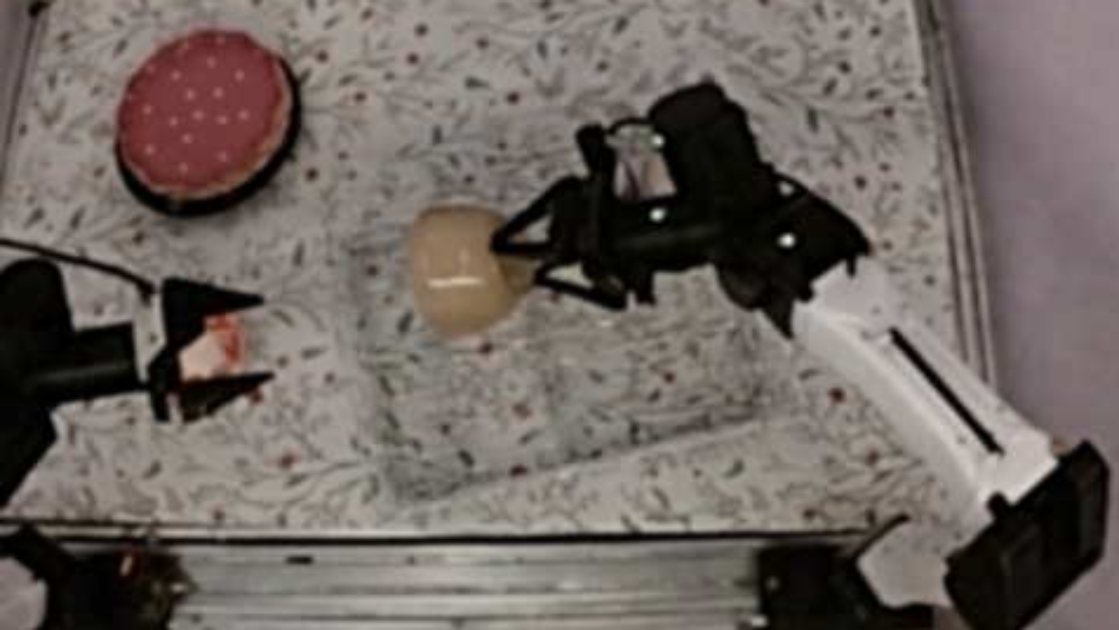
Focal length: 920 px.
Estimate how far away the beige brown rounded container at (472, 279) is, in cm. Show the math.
Real size ≈ 11.2 cm
Opposite edges: (430, 205), (499, 324)
Apparent size = sqrt((499 - 430)^2 + (324 - 205)^2) = 138 px
Depth = focal length * real size / apparent size = 920 * 11.2 / 138 = 74.7 cm
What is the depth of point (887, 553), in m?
0.718
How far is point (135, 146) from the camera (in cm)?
88.2
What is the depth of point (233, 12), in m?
0.962
